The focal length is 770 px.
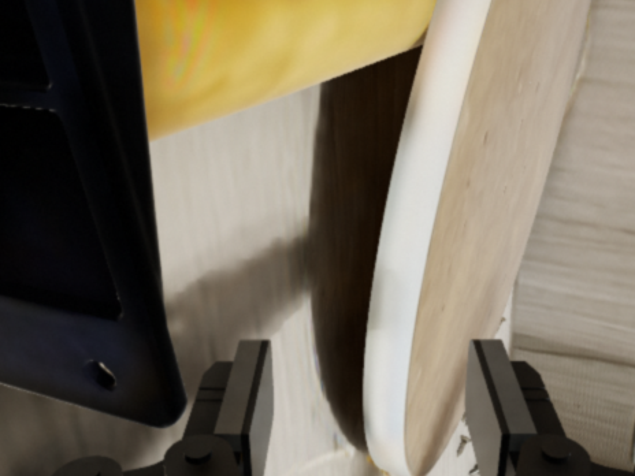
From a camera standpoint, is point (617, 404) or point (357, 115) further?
point (617, 404)

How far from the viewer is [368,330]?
21.4 cm

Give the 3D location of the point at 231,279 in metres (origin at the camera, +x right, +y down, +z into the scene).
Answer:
(-0.021, 0.010, 0.194)

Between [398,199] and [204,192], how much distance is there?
0.164 ft

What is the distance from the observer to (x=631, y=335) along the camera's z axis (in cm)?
48.7

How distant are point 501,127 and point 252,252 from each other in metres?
0.101

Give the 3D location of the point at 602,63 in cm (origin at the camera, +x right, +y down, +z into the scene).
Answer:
(15.7, -9.6, 42.6)

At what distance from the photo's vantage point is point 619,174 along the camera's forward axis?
44.7 centimetres

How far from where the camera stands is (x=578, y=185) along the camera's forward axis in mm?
461

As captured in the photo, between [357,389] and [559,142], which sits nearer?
[357,389]

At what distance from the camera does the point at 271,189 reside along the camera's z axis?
204 millimetres

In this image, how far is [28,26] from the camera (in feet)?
0.266

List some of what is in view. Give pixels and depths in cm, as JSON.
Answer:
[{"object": "round tabletop", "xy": [468, 157], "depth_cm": 21.5}]

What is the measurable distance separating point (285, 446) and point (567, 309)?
1.033ft

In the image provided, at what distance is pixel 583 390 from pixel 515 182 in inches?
10.04

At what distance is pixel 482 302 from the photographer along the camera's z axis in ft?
1.086

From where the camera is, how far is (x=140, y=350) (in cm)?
8.7

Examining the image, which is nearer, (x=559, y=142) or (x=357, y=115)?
(x=357, y=115)
